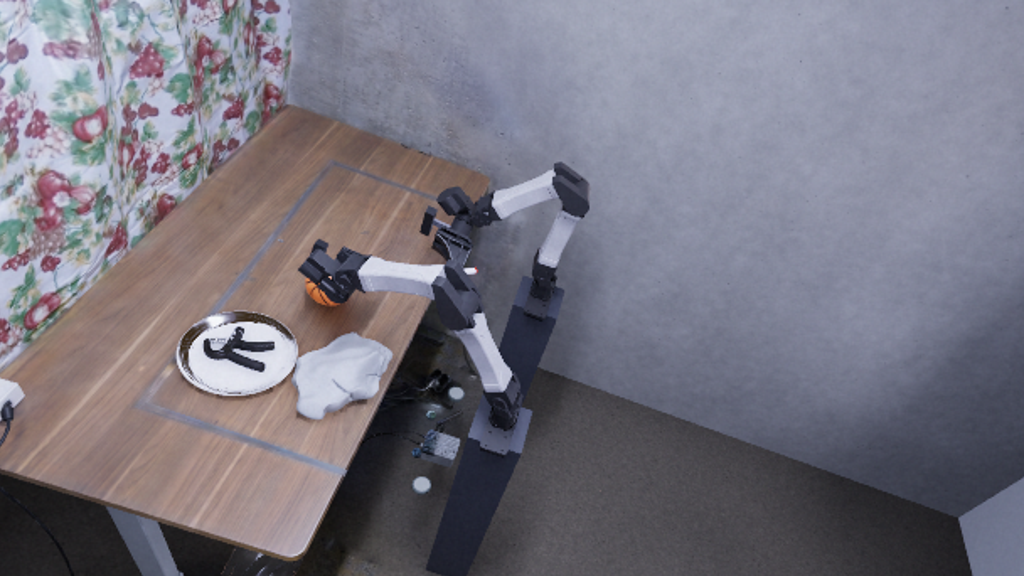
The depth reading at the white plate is 5.0 ft.
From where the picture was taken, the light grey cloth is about 5.0 ft away.
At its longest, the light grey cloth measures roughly 0.8 ft.
